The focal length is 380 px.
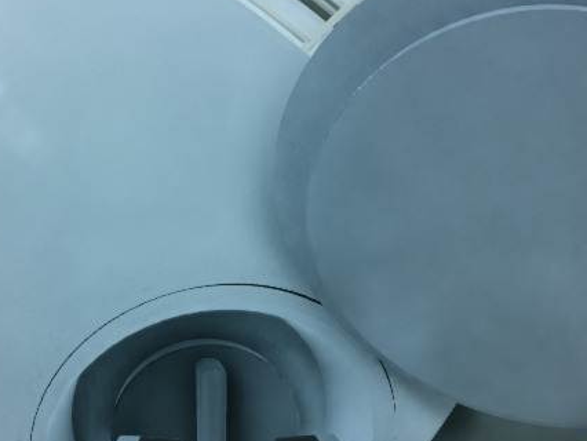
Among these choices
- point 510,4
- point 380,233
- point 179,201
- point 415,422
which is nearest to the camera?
point 510,4

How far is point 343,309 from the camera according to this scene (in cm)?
8.6

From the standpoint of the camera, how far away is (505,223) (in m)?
0.05

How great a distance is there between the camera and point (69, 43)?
78mm

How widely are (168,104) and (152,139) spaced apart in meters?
0.01

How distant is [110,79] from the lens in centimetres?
8.1

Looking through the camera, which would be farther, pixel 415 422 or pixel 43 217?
pixel 415 422

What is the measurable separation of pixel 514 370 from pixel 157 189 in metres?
0.09

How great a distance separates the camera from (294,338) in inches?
5.15

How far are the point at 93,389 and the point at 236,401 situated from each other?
49mm

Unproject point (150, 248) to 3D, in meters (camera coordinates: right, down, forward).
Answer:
(-0.032, 0.006, 0.082)

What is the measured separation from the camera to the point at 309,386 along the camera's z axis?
0.13 metres

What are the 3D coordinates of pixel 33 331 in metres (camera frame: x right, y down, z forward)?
(-0.059, 0.024, 0.069)

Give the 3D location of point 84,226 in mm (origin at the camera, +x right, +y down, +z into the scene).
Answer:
(-47, 0, 76)

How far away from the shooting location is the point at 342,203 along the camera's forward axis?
0.06m

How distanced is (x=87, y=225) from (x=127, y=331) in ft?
0.09

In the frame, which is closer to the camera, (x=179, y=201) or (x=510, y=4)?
(x=510, y=4)

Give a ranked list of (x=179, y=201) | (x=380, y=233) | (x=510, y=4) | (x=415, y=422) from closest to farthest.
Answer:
(x=510, y=4) < (x=380, y=233) < (x=179, y=201) < (x=415, y=422)

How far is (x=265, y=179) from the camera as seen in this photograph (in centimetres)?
9.3

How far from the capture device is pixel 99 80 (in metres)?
0.08

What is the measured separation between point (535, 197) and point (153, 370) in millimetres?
108

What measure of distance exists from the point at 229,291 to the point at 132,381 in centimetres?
4.8

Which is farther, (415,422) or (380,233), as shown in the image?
(415,422)
